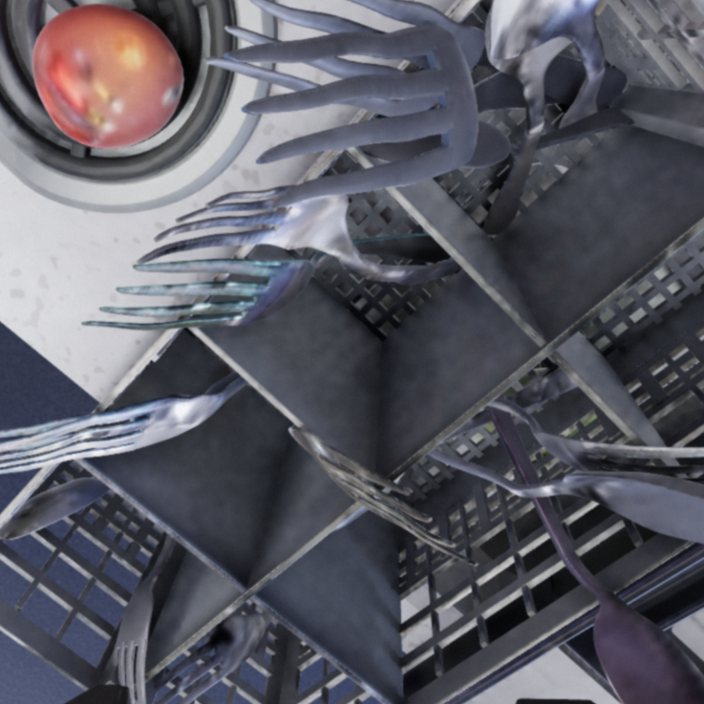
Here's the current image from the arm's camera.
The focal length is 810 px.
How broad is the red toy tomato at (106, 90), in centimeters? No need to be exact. 4cm.
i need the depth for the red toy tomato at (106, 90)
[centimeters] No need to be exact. 24cm.
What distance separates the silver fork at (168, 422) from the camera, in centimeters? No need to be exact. 23cm.
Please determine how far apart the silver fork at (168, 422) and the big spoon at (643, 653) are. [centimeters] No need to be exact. 14cm.
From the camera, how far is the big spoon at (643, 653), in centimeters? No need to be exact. 20cm.
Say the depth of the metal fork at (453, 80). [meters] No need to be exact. 0.15m.
